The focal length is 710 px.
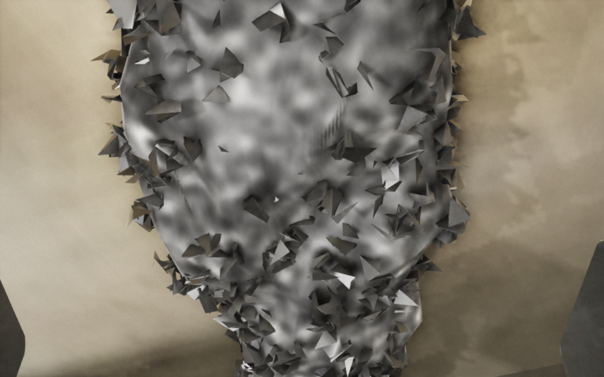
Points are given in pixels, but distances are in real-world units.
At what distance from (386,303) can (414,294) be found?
11mm

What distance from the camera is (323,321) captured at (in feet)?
0.417

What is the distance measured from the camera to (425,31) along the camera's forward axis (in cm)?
9.7

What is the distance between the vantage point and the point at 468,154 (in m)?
0.128

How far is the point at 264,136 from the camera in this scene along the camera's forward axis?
4.17 inches

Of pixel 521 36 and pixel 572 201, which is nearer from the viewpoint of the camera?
pixel 521 36

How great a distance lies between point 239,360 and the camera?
0.534 ft

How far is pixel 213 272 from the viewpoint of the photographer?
0.408ft

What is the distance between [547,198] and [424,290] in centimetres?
3.6

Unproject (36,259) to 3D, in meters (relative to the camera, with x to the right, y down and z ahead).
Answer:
(-0.058, 0.015, 0.154)

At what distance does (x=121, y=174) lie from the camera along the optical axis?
0.393ft

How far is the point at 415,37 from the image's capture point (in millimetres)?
96

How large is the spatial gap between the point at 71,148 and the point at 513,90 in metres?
0.079

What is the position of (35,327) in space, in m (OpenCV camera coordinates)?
(-0.065, 0.034, 0.173)

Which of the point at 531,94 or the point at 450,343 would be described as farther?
the point at 450,343

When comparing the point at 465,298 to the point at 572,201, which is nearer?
the point at 572,201

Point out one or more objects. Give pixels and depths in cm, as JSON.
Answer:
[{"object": "shaggy grey cylinder", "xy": [348, 136], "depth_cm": 10.3}]
